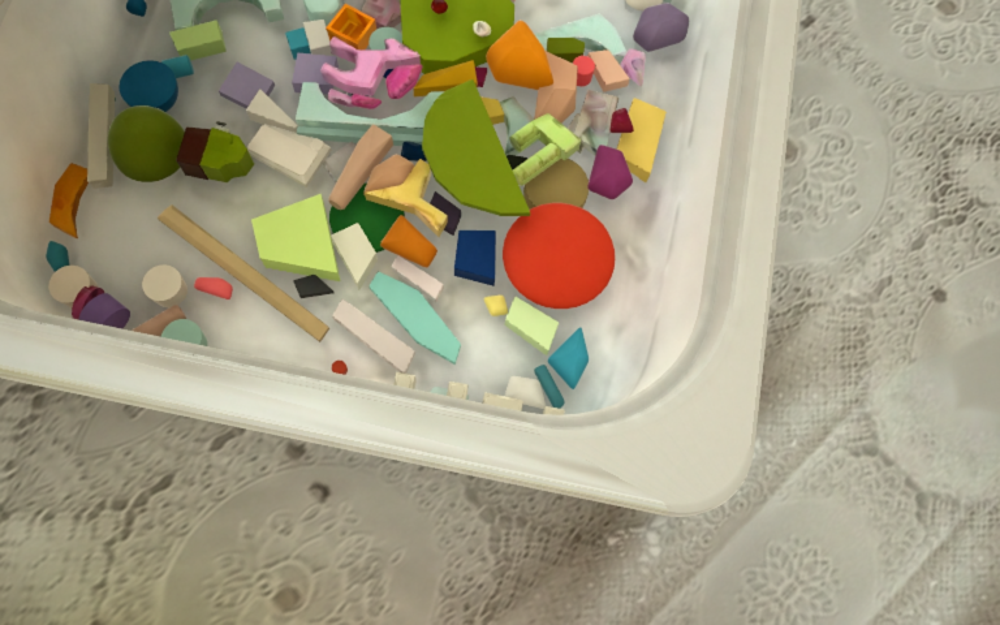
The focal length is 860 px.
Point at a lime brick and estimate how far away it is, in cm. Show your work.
Position in the image: (525, 327)
Edges: (508, 312), (553, 339)
Apparent size = √((553 − 508)² + (339 − 312)²) = 52 px
Actual size ≈ 2.1 cm
Depth = focal length × actual size / apparent size = 860 × 2.1 / 52 = 34.7 cm
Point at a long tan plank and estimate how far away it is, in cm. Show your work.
Position in the image: (211, 250)
Edges: (163, 211), (325, 333)
Apparent size = √((325 − 163)² + (333 − 211)²) = 203 px
Actual size ≈ 8.8 cm
Depth = focal length × actual size / apparent size = 860 × 8.8 / 203 = 37.3 cm
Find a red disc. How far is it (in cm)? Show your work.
Position in the image: (547, 241)
Edges: (502, 255), (614, 255)
Apparent size = 614 − 502 = 112 px
Actual size ≈ 4.7 cm
Depth = focal length × actual size / apparent size = 860 × 4.7 / 112 = 36.1 cm
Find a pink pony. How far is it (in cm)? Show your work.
Position in the image: (370, 69)
Edges: (320, 71), (419, 75)
Apparent size = √((419 − 320)² + (75 − 71)²) = 99 px
Actual size ≈ 4.3 cm
Depth = focal length × actual size / apparent size = 860 × 4.3 / 99 = 37.4 cm
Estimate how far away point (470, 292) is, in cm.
36.4
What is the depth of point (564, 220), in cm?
35.8
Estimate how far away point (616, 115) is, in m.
0.375
